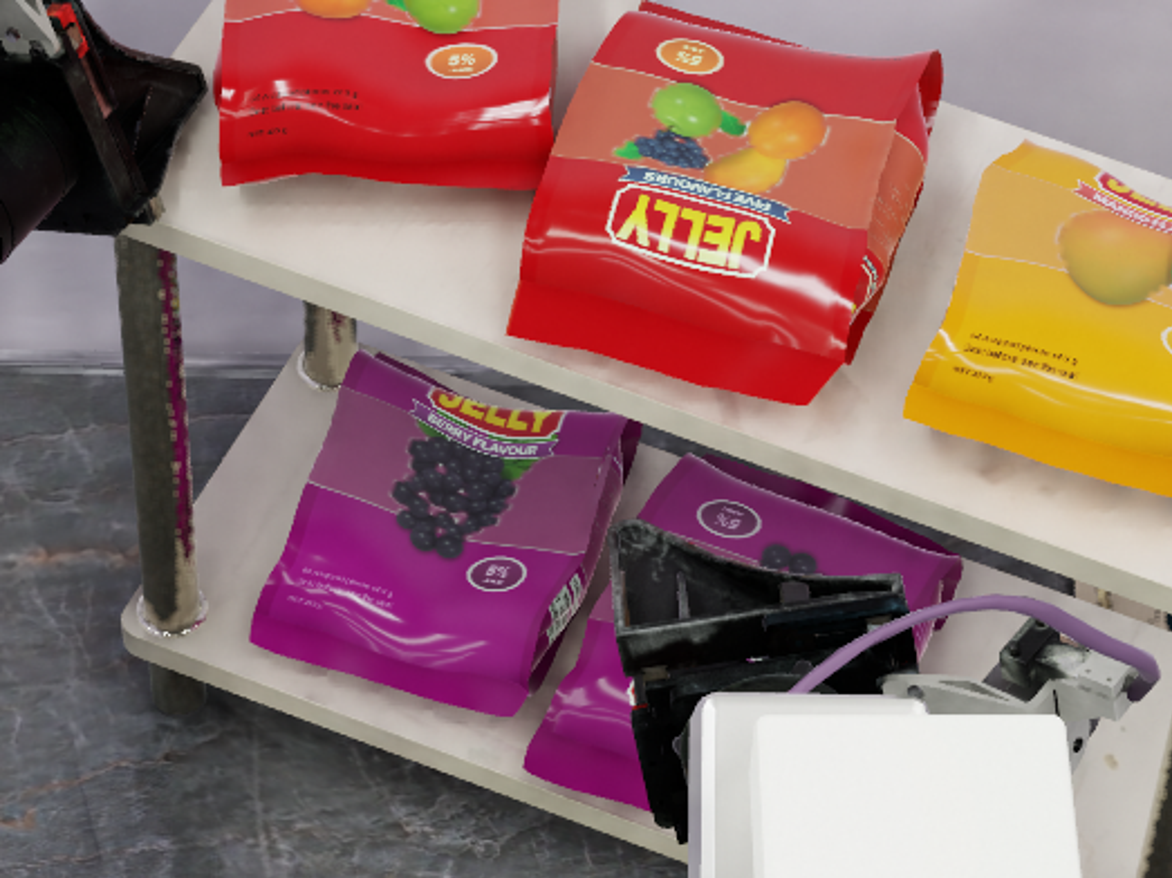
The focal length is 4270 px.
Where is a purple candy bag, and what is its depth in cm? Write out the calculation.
Position in the image: (487, 520)
Edges: (305, 483), (588, 583)
Size in pixels = sqrt((588 - 305)^2 + (583 - 483)^2) = 300 px
True size ≈ 13.4 cm
Depth = focal length * true size / size in pixels = 4270 * 13.4 / 300 = 190.7 cm
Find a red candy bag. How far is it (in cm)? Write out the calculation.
Position in the image: (801, 211)
Edges: (549, 159), (902, 236)
Size in pixels = sqrt((902 - 549)^2 + (236 - 159)^2) = 361 px
True size ≈ 13.9 cm
Depth = focal length * true size / size in pixels = 4270 * 13.9 / 361 = 164.4 cm
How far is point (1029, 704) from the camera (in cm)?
145.6
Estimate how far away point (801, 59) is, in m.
1.687
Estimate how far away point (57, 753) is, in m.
1.936
